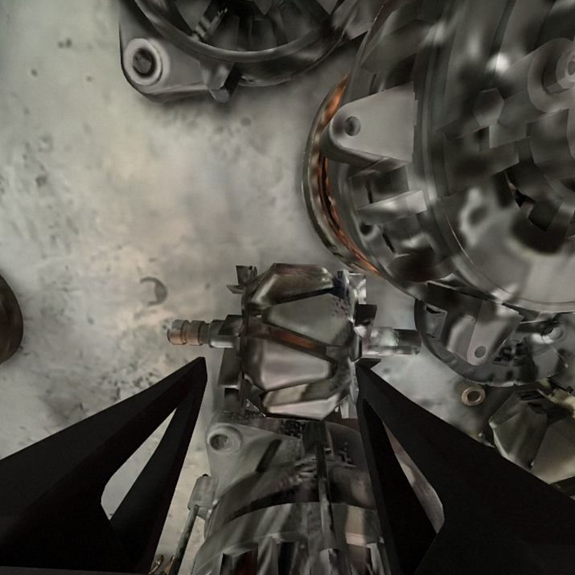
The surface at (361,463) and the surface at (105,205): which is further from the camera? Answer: the surface at (105,205)
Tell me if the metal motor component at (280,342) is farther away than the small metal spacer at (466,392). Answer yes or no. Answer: no
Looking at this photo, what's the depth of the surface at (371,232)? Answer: 8.6 centimeters
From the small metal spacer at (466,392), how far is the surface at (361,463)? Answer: 11.6 centimeters
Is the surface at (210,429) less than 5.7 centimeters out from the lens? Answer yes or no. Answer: no
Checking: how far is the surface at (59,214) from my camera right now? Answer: 16.7 centimeters
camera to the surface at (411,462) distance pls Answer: 15.3 centimeters
